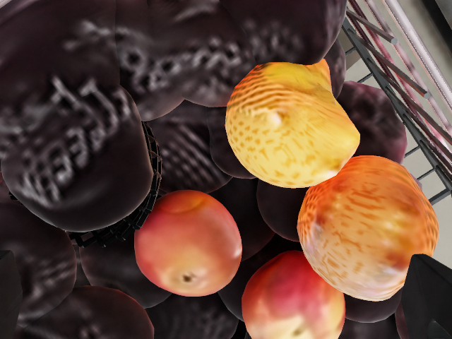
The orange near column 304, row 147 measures 6.6 centimetres across.
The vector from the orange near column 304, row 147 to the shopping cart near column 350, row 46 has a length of 52.8 centimetres.
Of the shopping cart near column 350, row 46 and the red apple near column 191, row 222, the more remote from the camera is the shopping cart.
